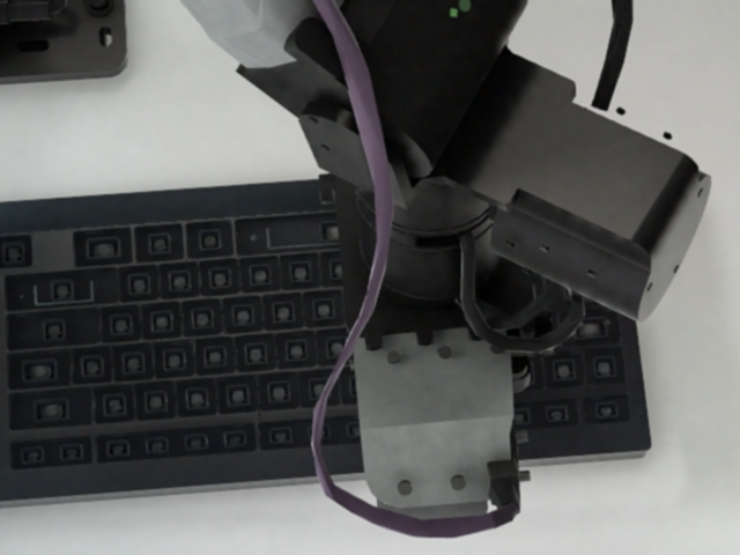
The surface at (465,211) has a depth from the camera of 70 cm.
Between the surface at (323,91) and the surface at (209,488), the more distant from the lens is the surface at (209,488).
The surface at (319,365) appears at a camera distance of 91 cm.
The distance between the lens and the surface at (65,451) is 91 cm.
Looking through the camera, the surface at (318,139) is about 64 cm away.
The z-distance from the camera to the surface at (409,44) is 61 cm.
The actual distance between the surface at (465,211) and the surface at (409,44) is close to 11 cm.
